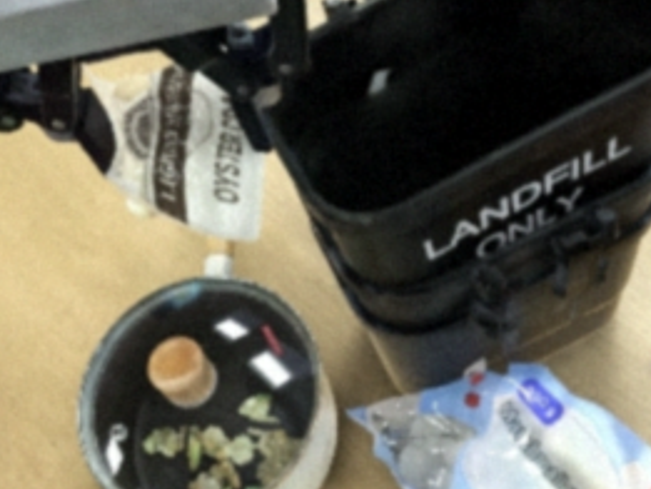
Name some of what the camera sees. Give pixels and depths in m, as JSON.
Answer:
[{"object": "glass lid", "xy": [190, 435], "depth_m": 0.537}, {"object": "snack bag", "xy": [178, 168], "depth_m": 0.324}, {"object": "landfill bin", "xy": [535, 116], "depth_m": 0.559}]

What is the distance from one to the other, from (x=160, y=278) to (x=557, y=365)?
324mm

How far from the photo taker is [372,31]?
45.2 centimetres

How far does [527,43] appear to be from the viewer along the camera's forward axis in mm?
508

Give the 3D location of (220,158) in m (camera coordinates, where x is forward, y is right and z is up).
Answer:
(0.332, -0.041, 0.034)

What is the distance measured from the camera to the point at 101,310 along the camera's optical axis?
2.355 ft

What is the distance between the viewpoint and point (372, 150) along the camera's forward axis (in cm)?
52.6

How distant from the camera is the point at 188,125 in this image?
1.108 ft

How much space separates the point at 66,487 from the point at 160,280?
179 millimetres

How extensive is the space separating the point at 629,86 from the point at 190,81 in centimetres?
18.8

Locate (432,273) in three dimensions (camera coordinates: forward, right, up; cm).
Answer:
(43.5, 5.3, -1.4)

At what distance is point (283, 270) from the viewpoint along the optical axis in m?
0.704

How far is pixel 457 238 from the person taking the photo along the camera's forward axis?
418 mm

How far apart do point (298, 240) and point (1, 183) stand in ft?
1.023

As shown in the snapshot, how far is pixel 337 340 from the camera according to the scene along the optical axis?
0.664m
